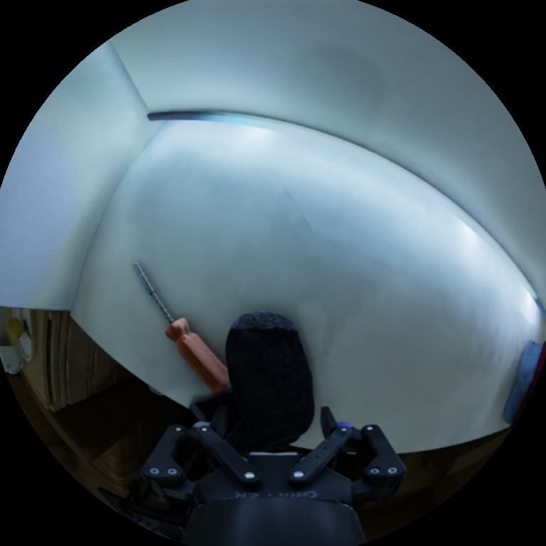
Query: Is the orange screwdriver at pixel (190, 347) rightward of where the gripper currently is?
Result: no
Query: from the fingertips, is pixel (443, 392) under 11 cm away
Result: no
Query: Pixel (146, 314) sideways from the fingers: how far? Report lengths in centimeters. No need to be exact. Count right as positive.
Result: -16
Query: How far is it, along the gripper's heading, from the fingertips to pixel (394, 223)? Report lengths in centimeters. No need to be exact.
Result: 4
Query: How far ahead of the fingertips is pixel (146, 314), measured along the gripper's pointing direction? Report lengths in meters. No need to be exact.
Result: 0.04
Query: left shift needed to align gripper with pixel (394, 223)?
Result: no
